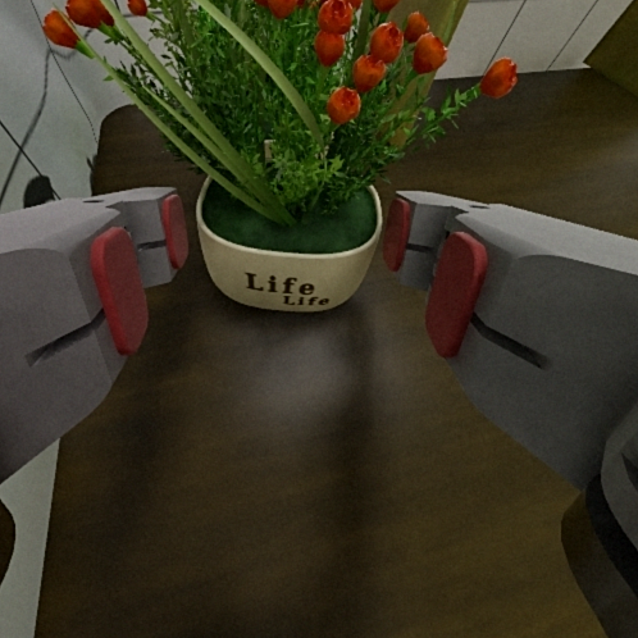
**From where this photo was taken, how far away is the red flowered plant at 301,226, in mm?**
147 mm

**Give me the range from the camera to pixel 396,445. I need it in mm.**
177 mm

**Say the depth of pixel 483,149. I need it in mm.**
306 mm

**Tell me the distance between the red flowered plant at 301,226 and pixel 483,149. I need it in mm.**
288 mm

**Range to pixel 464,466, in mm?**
180 mm

